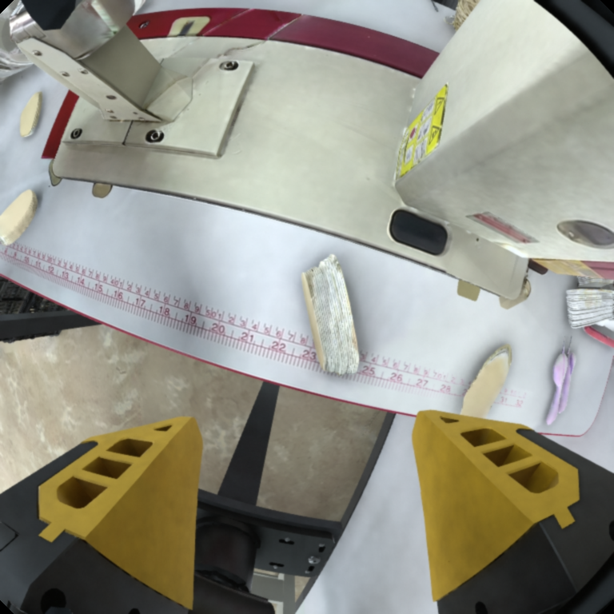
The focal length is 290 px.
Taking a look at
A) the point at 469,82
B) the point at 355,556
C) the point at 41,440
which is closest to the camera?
the point at 469,82

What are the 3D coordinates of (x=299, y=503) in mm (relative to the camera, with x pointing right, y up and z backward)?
(-32, -824, -1039)

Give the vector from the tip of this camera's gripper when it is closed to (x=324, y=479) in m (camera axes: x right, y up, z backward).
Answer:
(0.072, -0.655, -0.949)

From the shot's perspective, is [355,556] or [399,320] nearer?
[399,320]

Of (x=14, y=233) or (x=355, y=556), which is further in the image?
(x=355, y=556)

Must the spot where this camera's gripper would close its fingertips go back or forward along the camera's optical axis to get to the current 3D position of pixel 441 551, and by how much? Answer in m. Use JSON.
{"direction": "back", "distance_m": 0.035}

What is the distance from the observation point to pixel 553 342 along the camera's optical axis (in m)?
0.24

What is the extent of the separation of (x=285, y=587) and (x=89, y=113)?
4.892 ft

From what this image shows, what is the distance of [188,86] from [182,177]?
89mm

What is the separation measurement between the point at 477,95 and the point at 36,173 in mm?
424

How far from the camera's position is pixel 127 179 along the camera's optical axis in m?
0.22

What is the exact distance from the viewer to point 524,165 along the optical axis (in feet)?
0.31

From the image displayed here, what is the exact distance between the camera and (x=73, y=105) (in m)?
0.20

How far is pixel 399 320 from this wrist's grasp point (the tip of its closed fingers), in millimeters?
165

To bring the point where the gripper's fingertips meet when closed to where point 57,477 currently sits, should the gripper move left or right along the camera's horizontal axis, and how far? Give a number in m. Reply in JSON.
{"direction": "left", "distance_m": 0.054}

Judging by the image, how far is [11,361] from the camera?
972 mm

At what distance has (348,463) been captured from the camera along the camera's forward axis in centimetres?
104.1

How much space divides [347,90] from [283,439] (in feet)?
3.54

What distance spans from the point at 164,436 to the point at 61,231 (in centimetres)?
28.4

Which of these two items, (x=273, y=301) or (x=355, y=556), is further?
(x=355, y=556)

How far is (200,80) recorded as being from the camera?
7.82 inches

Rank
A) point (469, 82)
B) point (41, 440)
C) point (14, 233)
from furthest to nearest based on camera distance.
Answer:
point (41, 440), point (14, 233), point (469, 82)

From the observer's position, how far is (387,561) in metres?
0.60

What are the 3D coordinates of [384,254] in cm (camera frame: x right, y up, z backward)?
(6.3, 4.3, -23.2)

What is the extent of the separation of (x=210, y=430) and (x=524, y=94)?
1190 millimetres

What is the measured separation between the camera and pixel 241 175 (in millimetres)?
221

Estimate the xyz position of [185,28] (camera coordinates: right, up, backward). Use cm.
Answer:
(-13.0, 30.0, -19.3)
